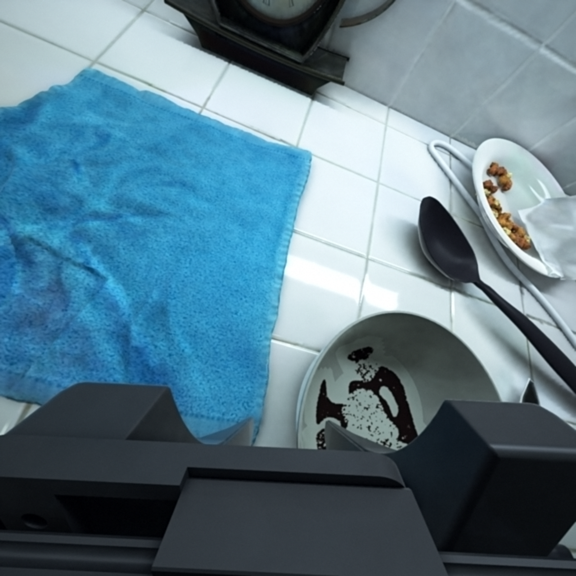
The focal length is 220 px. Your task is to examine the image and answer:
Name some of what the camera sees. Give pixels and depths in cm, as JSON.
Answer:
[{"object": "thin white rod", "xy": [566, 331], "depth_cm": 27.2}, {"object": "black serving spoon", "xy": [459, 254], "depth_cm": 25.8}]

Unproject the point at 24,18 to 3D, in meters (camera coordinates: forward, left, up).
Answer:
(0.218, 0.266, 0.271)

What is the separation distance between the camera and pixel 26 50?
8.22 inches

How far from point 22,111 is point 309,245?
0.911ft

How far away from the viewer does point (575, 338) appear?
26.9 centimetres

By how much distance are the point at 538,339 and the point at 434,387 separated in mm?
142

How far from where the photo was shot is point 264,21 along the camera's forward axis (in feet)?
0.772

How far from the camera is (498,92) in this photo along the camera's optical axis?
0.278m

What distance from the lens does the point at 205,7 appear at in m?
0.246

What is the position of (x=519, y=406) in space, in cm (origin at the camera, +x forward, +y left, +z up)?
(4.0, -4.3, -2.2)

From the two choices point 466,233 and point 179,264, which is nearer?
point 179,264

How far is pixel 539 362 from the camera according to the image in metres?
0.253

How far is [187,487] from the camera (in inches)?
1.06

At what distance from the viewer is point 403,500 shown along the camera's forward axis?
0.027m

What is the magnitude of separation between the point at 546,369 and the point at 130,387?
401 mm

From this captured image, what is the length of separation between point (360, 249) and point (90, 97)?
30.4cm

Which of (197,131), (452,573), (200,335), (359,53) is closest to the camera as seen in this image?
(452,573)

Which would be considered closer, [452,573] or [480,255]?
[452,573]
